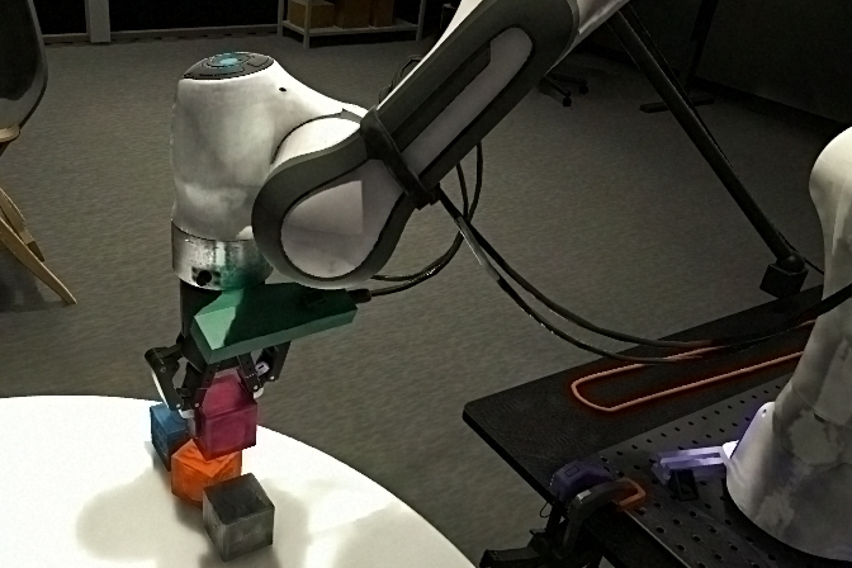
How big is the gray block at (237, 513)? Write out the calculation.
True span ≈ 7.4 cm
Edges: (225, 480), (252, 551)
Apparent span = √((252 − 225)² + (551 − 480)²) = 76 px
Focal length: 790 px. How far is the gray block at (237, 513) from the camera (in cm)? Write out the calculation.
Distance from the camera = focal length × true span ÷ apparent span = 790 × 7.4 ÷ 76 = 76.9 cm
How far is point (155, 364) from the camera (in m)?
0.69
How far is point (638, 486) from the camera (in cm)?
85.5
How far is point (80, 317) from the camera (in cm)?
247.4
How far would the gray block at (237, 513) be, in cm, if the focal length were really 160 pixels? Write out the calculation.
Distance from the camera = focal length × true span ÷ apparent span = 160 × 7.4 ÷ 76 = 15.6 cm
